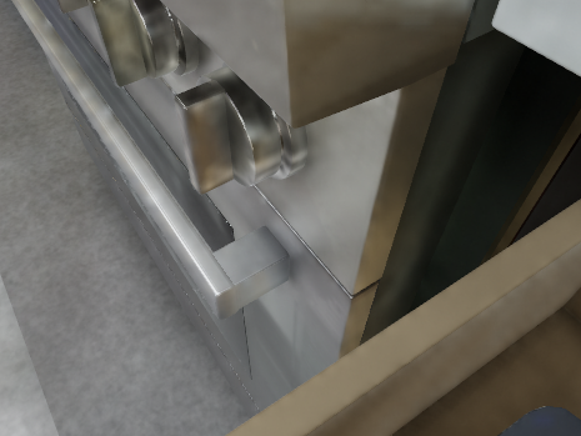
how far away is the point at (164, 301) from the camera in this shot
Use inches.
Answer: 38.0
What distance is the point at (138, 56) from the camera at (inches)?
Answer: 10.2
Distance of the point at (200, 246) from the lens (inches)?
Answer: 10.9
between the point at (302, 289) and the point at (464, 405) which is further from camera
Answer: point at (302, 289)
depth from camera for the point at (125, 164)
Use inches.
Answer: 12.5
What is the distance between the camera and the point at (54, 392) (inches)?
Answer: 33.5
